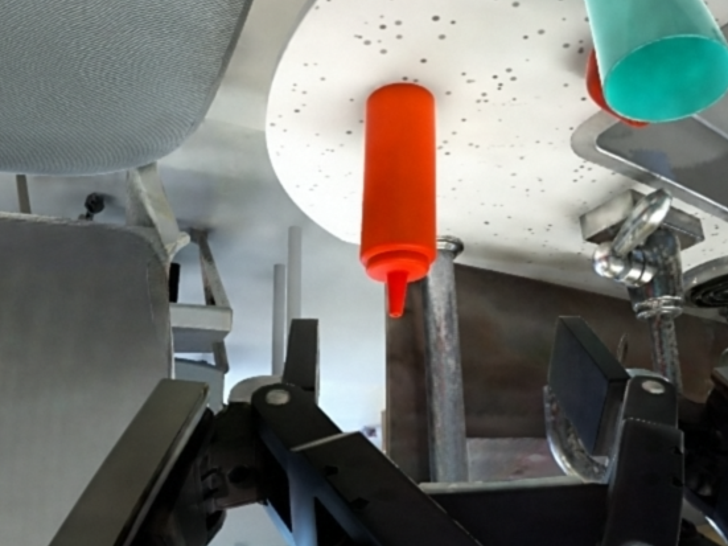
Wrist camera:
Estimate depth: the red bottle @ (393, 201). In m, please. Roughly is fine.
0.26
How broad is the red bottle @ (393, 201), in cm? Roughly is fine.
3
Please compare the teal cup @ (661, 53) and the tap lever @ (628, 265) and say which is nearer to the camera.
teal cup
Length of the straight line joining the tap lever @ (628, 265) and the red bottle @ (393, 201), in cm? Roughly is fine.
20
